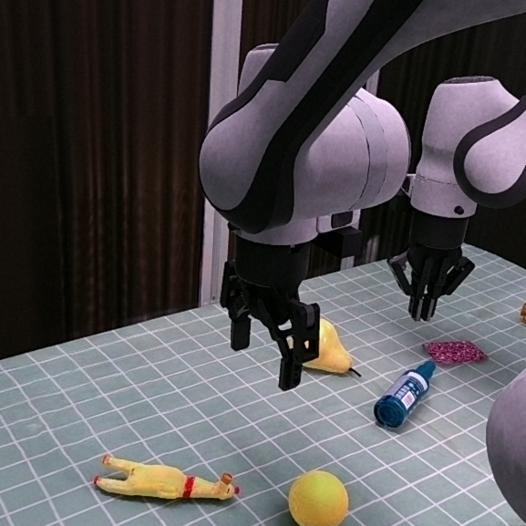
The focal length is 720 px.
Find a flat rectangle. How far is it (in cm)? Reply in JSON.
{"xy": [455, 348], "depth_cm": 113.6}
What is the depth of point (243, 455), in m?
0.877
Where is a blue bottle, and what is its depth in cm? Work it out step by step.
Position in the image: (397, 394)
Edge pixels: (392, 384), (417, 405)
Size in the image = sqrt((417 - 392)^2 + (405 - 384)^2) = 33 px
True size ≈ 4.2 cm
Depth = focal length * true size / size in the image = 720 * 4.2 / 33 = 91.6 cm
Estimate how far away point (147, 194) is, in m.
1.221
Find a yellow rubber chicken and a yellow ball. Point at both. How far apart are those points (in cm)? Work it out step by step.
Yellow rubber chicken: at (169, 479), depth ≈ 78.4 cm
Yellow ball: at (320, 490), depth ≈ 73.9 cm
Difference across the image ≈ 16.0 cm
Depth difference = 78.4 - 73.9 = 4.5 cm
Straight-line distance = sqrt(difference across the image^2 + depth difference^2) = sqrt(16.0^2 + 4.5^2) = 16.6 cm
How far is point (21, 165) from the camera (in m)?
1.122
